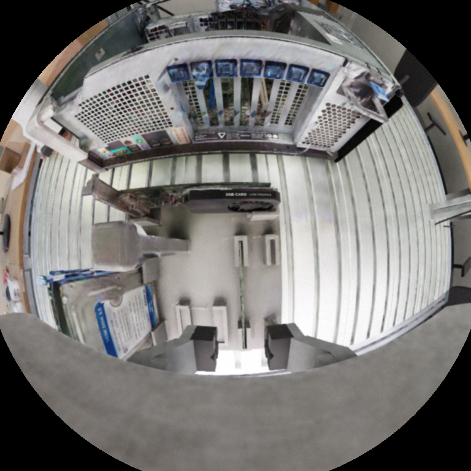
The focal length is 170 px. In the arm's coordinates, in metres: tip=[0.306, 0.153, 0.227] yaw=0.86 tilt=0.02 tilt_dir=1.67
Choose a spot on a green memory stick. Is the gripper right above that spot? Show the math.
Green memory stick: pixel (240, 243)
Spot straight below the gripper: (237, 283)
Gap right in the picture ≈ 0.003 m
Gap up in the picture ≈ 0.050 m
Picture right, in the arm's axes = (cos(yaw), sin(yaw)) = (cos(0.86), sin(0.86)) = (0.652, 0.758)
Picture up, in the arm's axes = (-sin(yaw), cos(yaw)) = (-0.758, 0.652)
Move = gap right * picture right + gap up * picture up = 0.003 * (0.652, 0.758) + 0.050 * (-0.758, 0.652) = (-0.036, 0.035) m
Target = tip + move = (0.306, 0.153) + (-0.036, 0.035) = (0.270, 0.188) m
Length of the move = sqrt((-0.036)^2 + 0.035^2) = 0.050 m
Lined up (within 0.02 m)? 0.050 >= 0.02, so no
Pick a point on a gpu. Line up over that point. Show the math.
Gpu: pixel (171, 194)
Spot straight below the gripper: (237, 283)
Gap right in the picture ≈ -0.062 m
Gap up in the picture ≈ 0.097 m
Picture right, in the arm's axes = (cos(yaw), sin(yaw)) = (cos(0.86), sin(0.86)) = (0.652, 0.758)
Picture up, in the arm's axes = (-sin(yaw), cos(yaw)) = (-0.758, 0.652)
Move = gap right * picture right + gap up * picture up = -0.062 * (0.652, 0.758) + 0.097 * (-0.758, 0.652) = (-0.114, 0.016) m
Target = tip + move = (0.306, 0.153) + (-0.114, 0.016) = (0.192, 0.169) m
Length of the move = sqrt((-0.114)^2 + 0.016^2) = 0.115 m
Lined up to begin with (within 0.02 m)? 0.115 >= 0.02, so no
